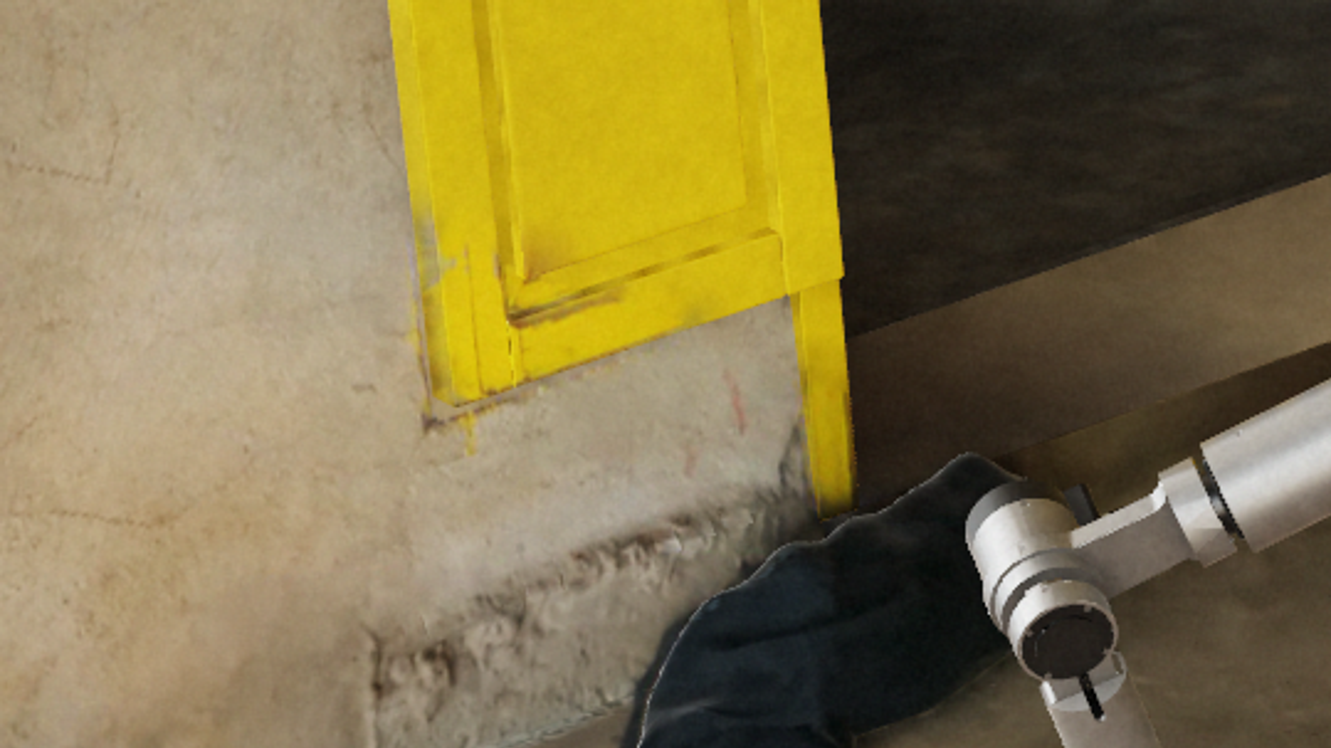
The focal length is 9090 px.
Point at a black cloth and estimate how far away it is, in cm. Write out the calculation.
Location: (776, 675)
Edge pixels: (777, 550), (898, 720)
Size in the image = √((898 - 777)² + (720 - 550)²) = 209 px
Physical size ≈ 12.5 cm
Distance = focal length · physical size / size in the image = 9090 · 12.5 / 209 = 543.7 cm
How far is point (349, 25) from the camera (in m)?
4.96
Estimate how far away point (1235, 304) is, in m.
5.51
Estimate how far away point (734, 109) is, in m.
5.10
